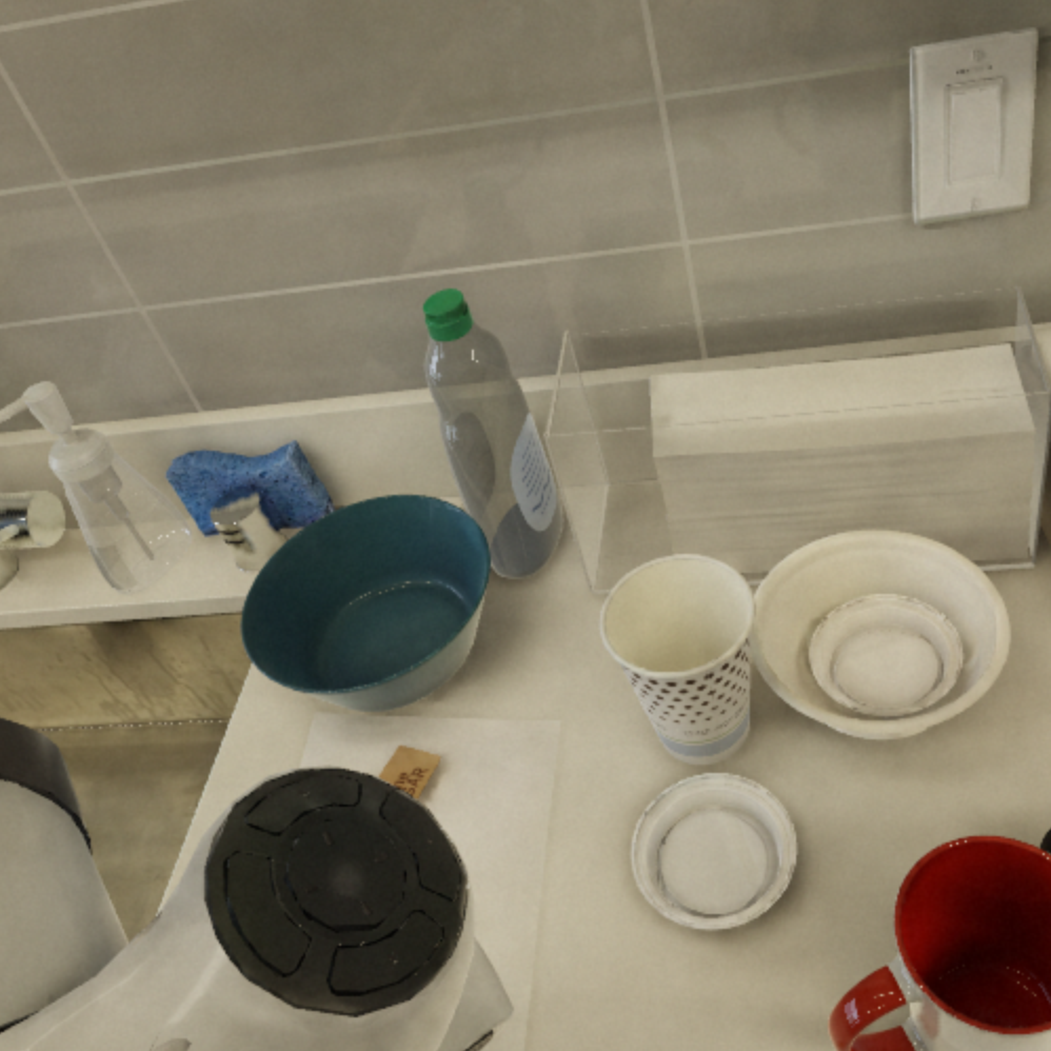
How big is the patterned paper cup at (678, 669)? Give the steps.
Actual size ≈ 13.0 cm
Edges: (678, 553), (678, 759)
Size in pixels = 759 − 553 = 206 px
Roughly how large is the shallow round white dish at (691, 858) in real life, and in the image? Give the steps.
Actual size ≈ 9.4 cm
Edges: (656, 909), (771, 794)
Size in pixels = √((771 − 656)² + (909 − 794)²) = 163 px
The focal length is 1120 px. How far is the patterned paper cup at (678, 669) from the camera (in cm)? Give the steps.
Distance from the camera = focal length × actual size ÷ size in pixels = 1120 × 13.0 ÷ 206 = 70.7 cm
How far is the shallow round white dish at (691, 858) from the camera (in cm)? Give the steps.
Distance from the camera = focal length × actual size ÷ size in pixels = 1120 × 9.4 ÷ 163 = 64.6 cm
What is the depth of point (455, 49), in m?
0.671
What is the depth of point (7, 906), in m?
0.290
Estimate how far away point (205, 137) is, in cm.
72.2
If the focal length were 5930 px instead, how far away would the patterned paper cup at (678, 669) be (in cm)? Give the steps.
Distance from the camera = focal length × actual size ÷ size in pixels = 5930 × 13.0 ÷ 206 = 374.2 cm
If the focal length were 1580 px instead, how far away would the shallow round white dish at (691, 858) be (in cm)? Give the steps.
Distance from the camera = focal length × actual size ÷ size in pixels = 1580 × 9.4 ÷ 163 = 91.1 cm
